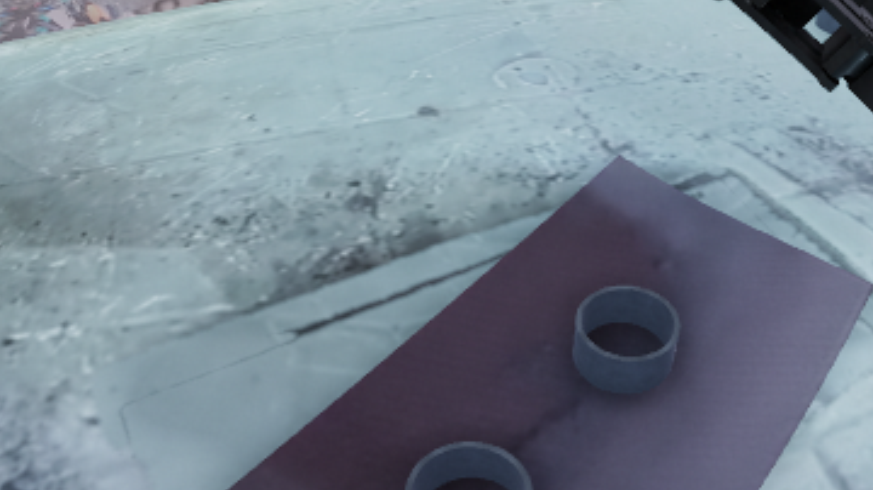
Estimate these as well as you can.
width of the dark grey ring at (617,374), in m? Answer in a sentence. A grasp on the dark grey ring at (617,374) requires a jaw opening of about 0.028 m.
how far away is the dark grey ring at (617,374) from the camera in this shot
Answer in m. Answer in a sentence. The camera sees the dark grey ring at (617,374) at a depth of 0.202 m.
